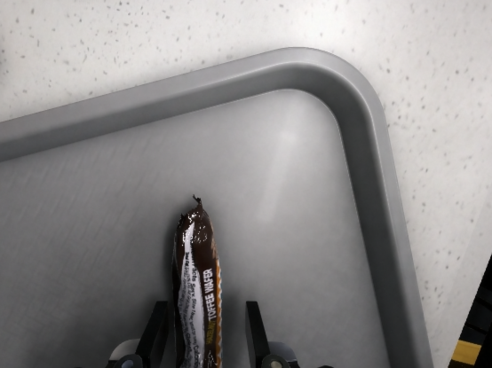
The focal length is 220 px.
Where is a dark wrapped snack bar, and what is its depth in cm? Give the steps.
Pixel: (204, 298)
Endpoints: (172, 287), (222, 286)
Apparent span = sqrt((222 - 172)^2 + (287 - 286)^2) = 50 px
Real span ≈ 3.1 cm
Distance from the camera = focal length * real span / apparent span = 220 * 3.1 / 50 = 13.6 cm
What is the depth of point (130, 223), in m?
0.15
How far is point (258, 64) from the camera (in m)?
0.13
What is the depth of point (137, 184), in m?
0.15
